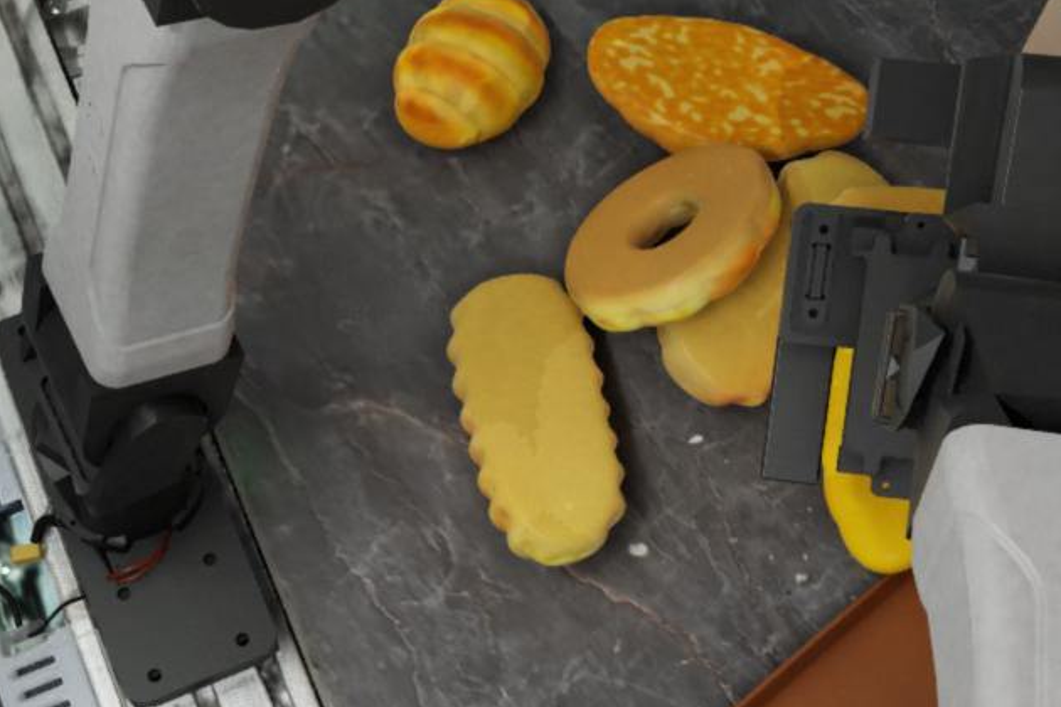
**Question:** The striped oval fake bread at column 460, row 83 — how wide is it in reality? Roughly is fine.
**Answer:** It's about 9 cm across.

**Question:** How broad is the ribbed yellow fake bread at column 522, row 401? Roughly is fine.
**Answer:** About 6 cm.

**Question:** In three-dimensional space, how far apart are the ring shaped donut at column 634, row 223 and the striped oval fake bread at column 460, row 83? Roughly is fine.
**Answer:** I get 11 cm.

